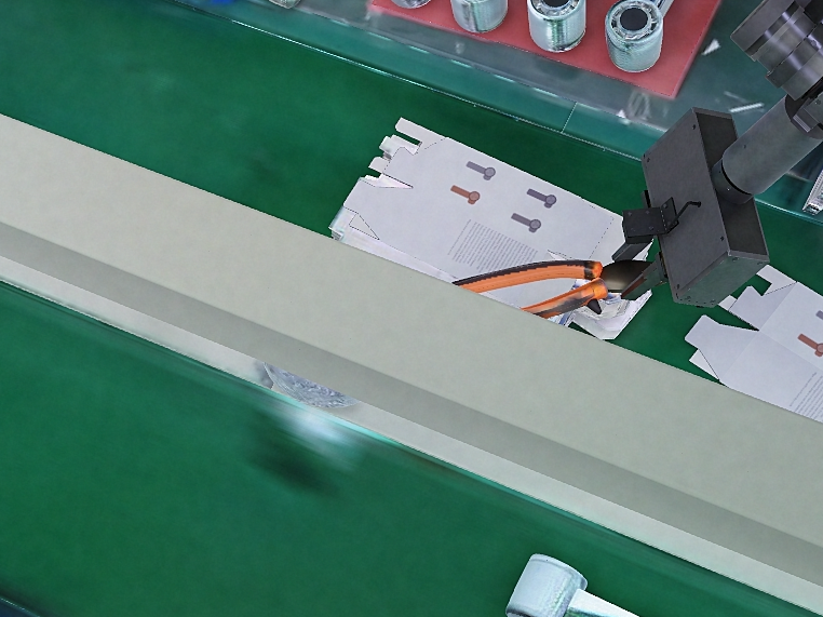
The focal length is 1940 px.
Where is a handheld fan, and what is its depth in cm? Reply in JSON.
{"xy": [624, 24], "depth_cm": 201.1}
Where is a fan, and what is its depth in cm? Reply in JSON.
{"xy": [567, 604], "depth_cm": 178.0}
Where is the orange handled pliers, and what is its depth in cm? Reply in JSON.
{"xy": [603, 282], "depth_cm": 178.6}
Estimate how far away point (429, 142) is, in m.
1.976
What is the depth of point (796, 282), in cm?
193.1
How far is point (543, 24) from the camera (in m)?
2.037
